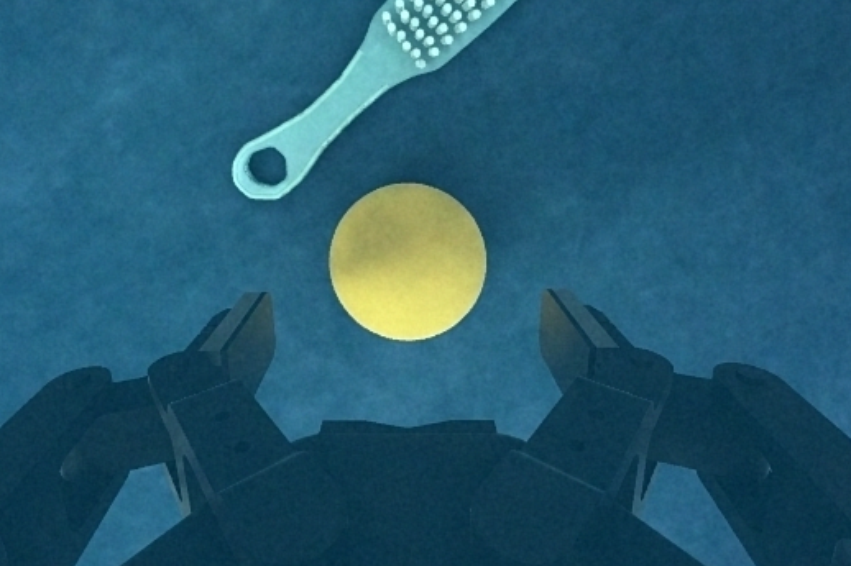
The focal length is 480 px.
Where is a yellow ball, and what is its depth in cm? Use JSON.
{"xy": [437, 260], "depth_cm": 16.9}
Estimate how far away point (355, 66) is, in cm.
20.5
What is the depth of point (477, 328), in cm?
24.3
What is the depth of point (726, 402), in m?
0.090
